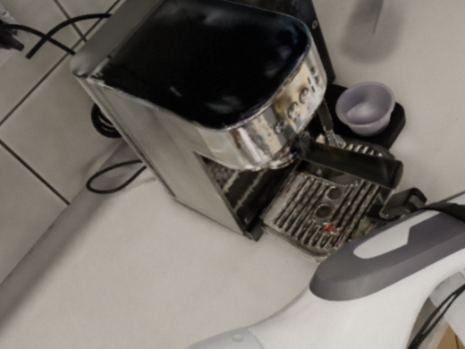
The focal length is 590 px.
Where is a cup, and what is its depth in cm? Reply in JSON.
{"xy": [363, 108], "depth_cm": 88.9}
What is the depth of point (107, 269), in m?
0.903
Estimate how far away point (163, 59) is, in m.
0.660
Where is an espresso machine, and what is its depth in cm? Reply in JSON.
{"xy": [213, 118], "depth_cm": 58.5}
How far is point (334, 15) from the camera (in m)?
1.067
